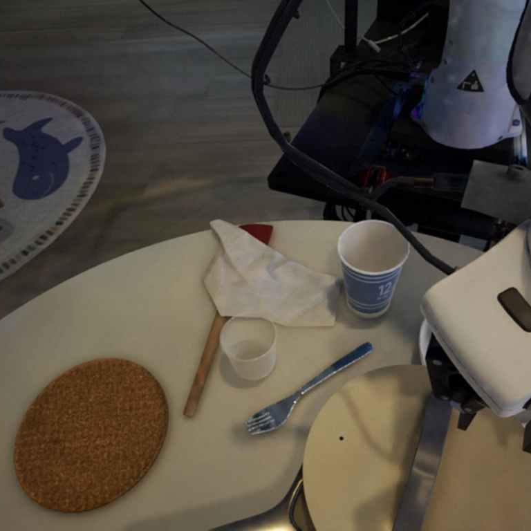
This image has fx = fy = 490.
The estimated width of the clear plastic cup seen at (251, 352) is 2.6 inches.
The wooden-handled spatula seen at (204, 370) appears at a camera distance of 24.7 inches.
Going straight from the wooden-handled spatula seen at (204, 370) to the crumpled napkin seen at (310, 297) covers 7.0 inches.
